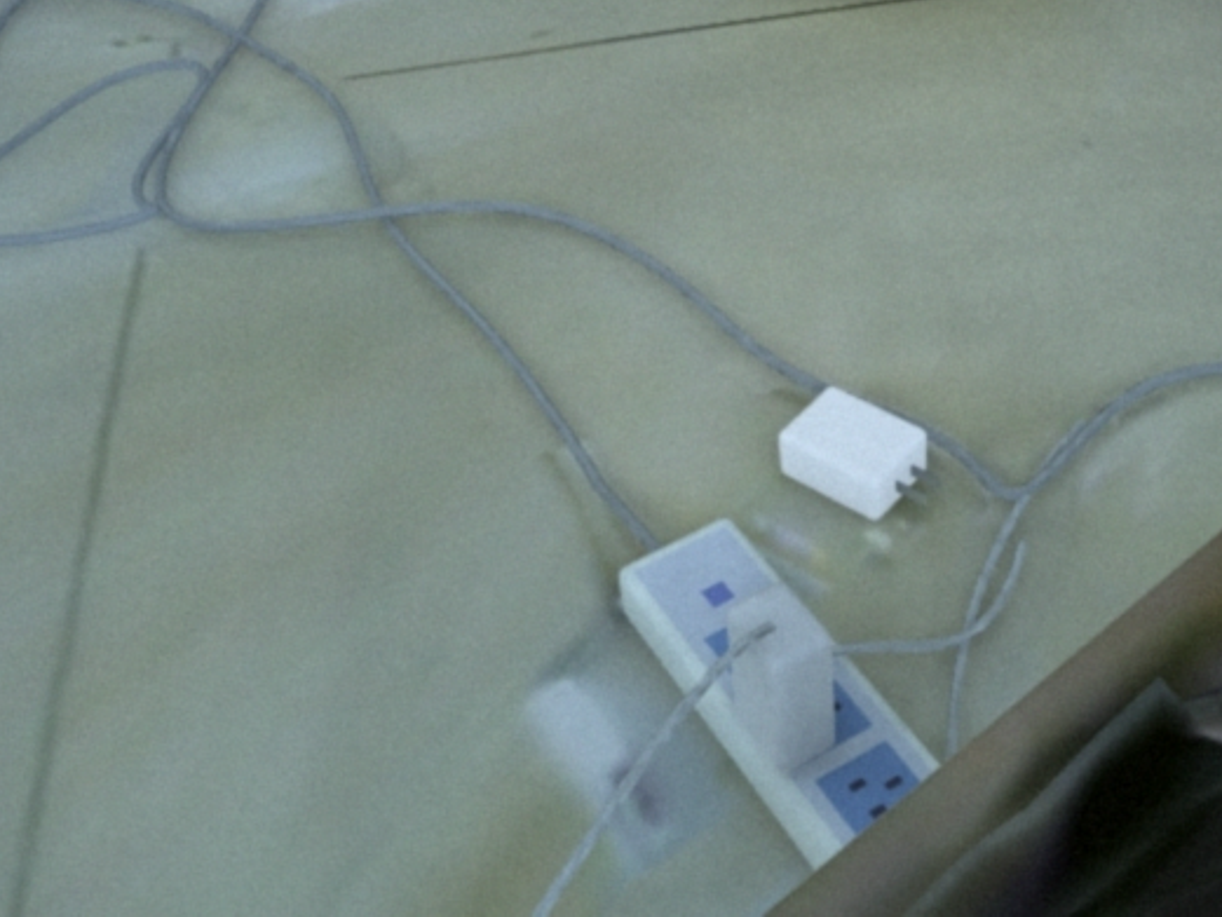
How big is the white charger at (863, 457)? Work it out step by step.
Physical span: about 6.1 cm
Opposite edges: (792, 422), (914, 483)
Span in pixels = sqrt((914 - 792)^2 + (483 - 422)^2) = 136 px
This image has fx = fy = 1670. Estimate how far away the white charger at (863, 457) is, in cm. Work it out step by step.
Depth = focal length * physical span / span in pixels = 1670 * 6.1 / 136 = 74.9 cm
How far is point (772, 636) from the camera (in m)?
0.580
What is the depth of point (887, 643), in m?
0.662
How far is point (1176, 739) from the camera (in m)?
0.291
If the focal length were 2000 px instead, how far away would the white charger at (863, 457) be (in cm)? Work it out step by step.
Depth = focal length * physical span / span in pixels = 2000 * 6.1 / 136 = 89.7 cm
